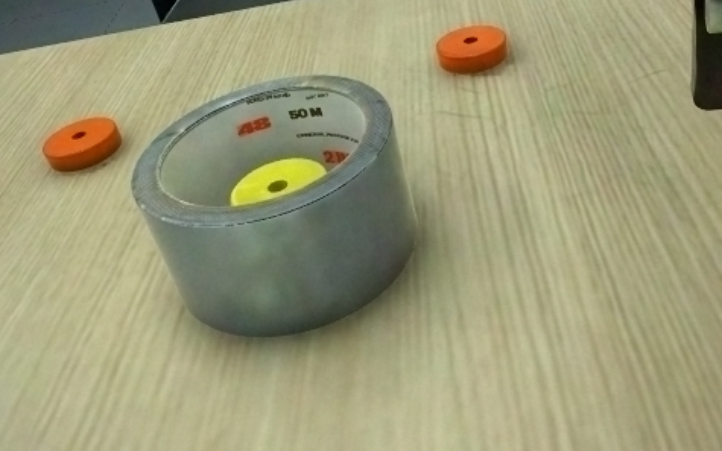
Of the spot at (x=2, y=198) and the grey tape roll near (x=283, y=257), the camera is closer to the grey tape roll near (x=283, y=257).
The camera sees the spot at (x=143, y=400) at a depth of 257 millimetres.
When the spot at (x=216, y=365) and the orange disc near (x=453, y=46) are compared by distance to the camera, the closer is the spot at (x=216, y=365).
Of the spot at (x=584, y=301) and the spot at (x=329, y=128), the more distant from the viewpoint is the spot at (x=329, y=128).
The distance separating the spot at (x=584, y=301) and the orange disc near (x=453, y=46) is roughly 187 millimetres.
